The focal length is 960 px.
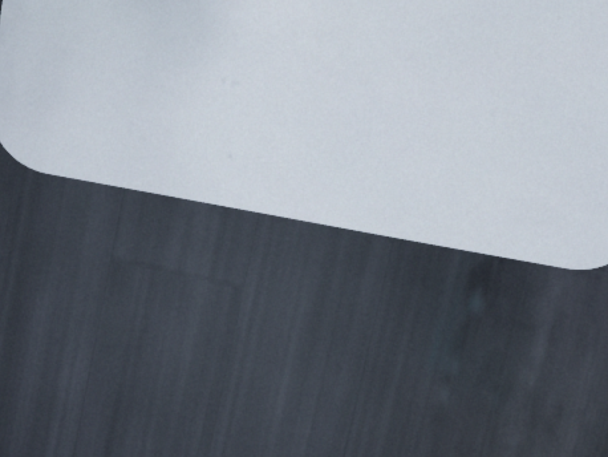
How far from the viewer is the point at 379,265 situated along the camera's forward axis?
1.368m

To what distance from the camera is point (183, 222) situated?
1.371m

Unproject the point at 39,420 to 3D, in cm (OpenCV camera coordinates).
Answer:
(-38.3, 27.4, 145.4)

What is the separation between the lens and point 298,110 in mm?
659

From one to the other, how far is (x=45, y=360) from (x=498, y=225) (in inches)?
36.76

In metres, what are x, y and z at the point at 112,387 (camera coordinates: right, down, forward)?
(-0.275, 0.225, 1.435)

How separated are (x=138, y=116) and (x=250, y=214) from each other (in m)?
0.698

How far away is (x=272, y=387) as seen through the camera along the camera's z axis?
55.92 inches

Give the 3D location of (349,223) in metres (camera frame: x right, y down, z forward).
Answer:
(0.032, -0.004, 0.676)

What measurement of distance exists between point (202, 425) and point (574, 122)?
36.50 inches

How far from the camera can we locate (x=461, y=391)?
1.404 m

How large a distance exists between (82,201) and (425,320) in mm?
511

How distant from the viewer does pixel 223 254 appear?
4.521 feet

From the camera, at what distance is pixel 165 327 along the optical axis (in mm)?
1409

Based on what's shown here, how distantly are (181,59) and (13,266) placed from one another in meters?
0.831

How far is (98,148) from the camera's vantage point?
67.4 cm

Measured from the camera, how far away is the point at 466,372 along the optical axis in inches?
55.01
